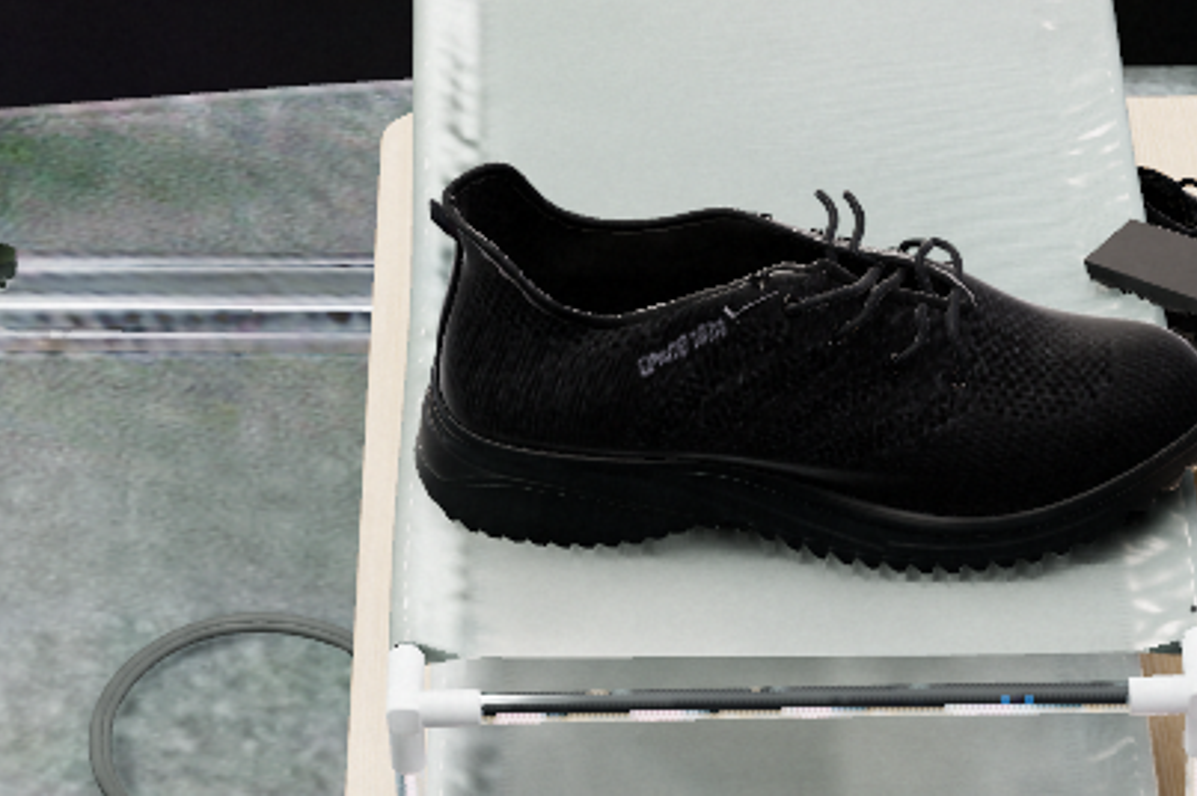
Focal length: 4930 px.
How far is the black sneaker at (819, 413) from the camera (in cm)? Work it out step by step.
Actual size ≈ 11.5 cm
Edges: (808, 549), (836, 208)
Size in pixels = √((836 - 808)² + (549 - 208)²) = 342 px
Depth = focal length · actual size / size in pixels = 4930 · 11.5 / 342 = 165.8 cm
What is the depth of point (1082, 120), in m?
1.87
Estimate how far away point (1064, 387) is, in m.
1.65
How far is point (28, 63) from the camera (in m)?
3.26
